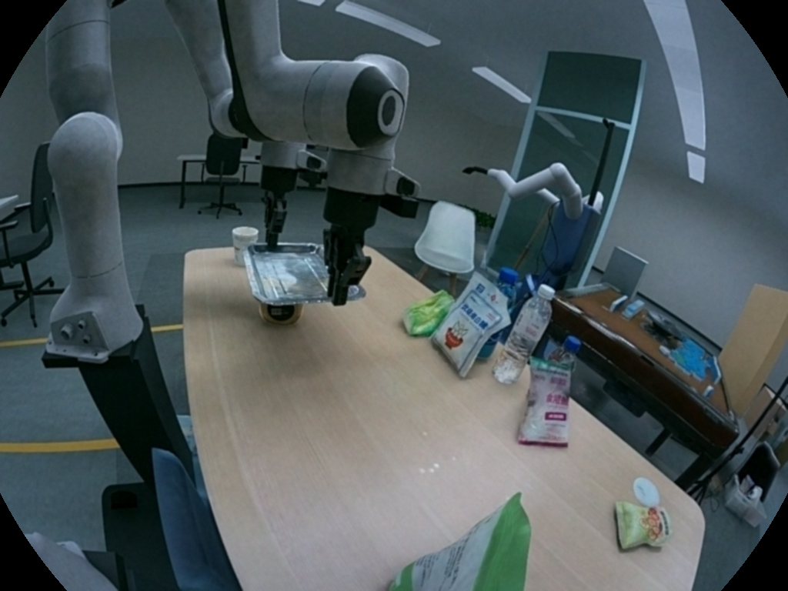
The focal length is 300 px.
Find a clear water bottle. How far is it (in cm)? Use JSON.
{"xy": [538, 313], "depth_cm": 51.7}
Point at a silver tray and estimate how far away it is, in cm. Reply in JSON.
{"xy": [269, 270], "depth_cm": 52.5}
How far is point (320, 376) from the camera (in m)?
0.500
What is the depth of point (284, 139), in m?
0.285
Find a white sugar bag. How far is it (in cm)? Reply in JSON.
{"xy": [468, 329], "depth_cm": 58.8}
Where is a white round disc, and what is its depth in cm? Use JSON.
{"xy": [642, 495], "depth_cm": 33.7}
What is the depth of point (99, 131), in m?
0.204
